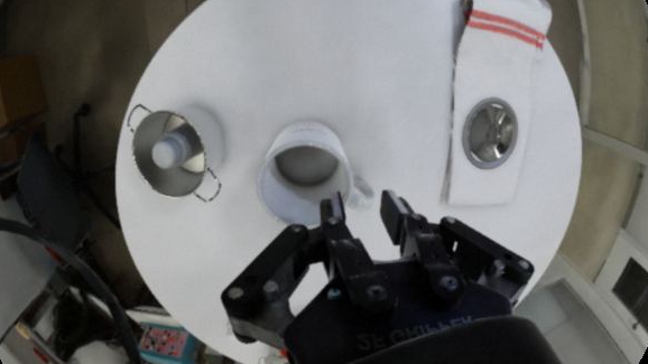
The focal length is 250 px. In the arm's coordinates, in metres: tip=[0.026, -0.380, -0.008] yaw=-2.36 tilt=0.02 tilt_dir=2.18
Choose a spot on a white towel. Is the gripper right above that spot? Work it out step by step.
White towel: at (521, 18)
Where the gripper would land: (352, 181)
Gap right in the image: about 0.232 m
Gap up in the image: about 0.188 m
Image right, in the arm's axes = (cos(yaw), sin(yaw)) = (cos(-2.36), sin(-2.36)) = (-0.710, -0.704)
Image up, in the arm's axes = (-sin(yaw), cos(yaw)) = (0.704, -0.710)
Move = gap right * image right + gap up * image up = 0.232 * (-0.710, -0.704) + 0.188 * (0.704, -0.710) = (-0.032, -0.297) m
Target = tip + move = (0.026, -0.380) + (-0.032, -0.297) = (-0.006, -0.677) m
Length of the move = sqrt((-0.032)^2 + (-0.297)^2) = 0.299 m
Lined up (within 0.02 m)? 0.299 >= 0.02, so no
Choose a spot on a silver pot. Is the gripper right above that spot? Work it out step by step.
Silver pot: at (166, 182)
Where the gripper would land: (352, 181)
Gap right in the image: about -0.205 m
Gap up in the image: about -0.019 m
Image right, in the arm's axes = (cos(yaw), sin(yaw)) = (cos(-2.36), sin(-2.36)) = (-0.710, -0.704)
Image up, in the arm's axes = (-sin(yaw), cos(yaw)) = (0.704, -0.710)
Move = gap right * image right + gap up * image up = -0.205 * (-0.710, -0.704) + (-0.019) * (0.704, -0.710) = (0.132, 0.158) m
Target = tip + move = (0.026, -0.380) + (0.132, 0.158) = (0.158, -0.222) m
Length of the move = sqrt(0.132^2 + 0.158^2) = 0.206 m
Lined up (within 0.02 m)? 0.206 >= 0.02, so no
